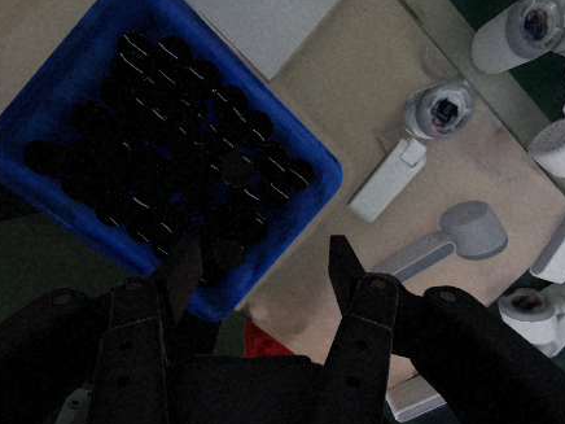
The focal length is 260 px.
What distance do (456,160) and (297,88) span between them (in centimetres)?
22.2

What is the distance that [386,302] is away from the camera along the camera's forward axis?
0.073 metres

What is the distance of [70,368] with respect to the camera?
79mm

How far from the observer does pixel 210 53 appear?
27.0 centimetres

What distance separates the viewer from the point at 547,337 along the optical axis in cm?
34.8

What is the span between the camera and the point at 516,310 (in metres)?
0.361

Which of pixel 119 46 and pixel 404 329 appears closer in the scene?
pixel 404 329

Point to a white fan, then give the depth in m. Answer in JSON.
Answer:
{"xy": [447, 117], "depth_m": 0.279}

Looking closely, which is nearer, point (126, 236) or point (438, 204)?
point (126, 236)

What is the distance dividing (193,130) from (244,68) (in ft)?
0.275

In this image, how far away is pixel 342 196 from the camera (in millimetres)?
336

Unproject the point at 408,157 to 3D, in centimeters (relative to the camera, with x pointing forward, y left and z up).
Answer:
(29.3, -14.1, 6.1)

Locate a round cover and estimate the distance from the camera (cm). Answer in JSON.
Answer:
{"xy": [235, 165], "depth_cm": 28.3}

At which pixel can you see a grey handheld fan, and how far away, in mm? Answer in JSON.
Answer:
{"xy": [463, 222], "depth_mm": 305}

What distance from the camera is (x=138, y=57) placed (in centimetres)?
26.5

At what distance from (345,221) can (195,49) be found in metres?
0.265

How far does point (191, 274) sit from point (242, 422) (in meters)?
0.076

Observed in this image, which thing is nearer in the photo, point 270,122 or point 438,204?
point 270,122

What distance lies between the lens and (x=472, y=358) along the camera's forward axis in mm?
73

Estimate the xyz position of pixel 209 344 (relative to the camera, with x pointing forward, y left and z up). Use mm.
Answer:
(550, 156, -280)
